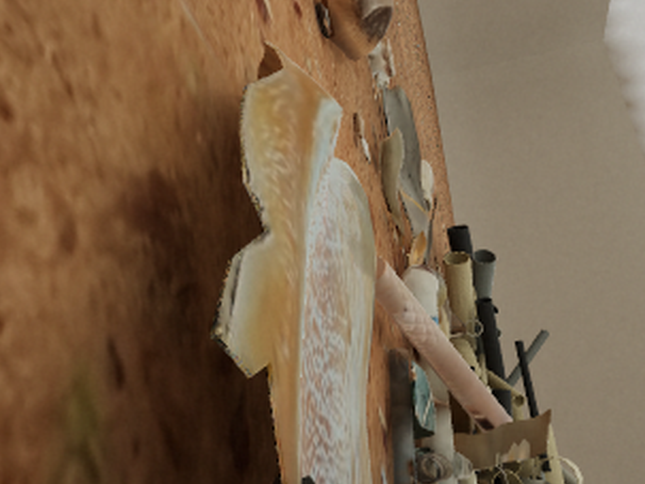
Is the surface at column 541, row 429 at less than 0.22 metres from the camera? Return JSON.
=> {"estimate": false}
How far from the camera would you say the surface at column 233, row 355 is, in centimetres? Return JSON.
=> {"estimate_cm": 12.0}
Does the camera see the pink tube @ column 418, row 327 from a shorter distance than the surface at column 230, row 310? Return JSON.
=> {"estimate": false}
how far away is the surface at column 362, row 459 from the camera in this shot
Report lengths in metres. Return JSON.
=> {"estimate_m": 0.332}
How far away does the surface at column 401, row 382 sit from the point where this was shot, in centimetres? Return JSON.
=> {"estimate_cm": 59.4}
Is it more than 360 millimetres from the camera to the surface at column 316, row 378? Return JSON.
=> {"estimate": false}
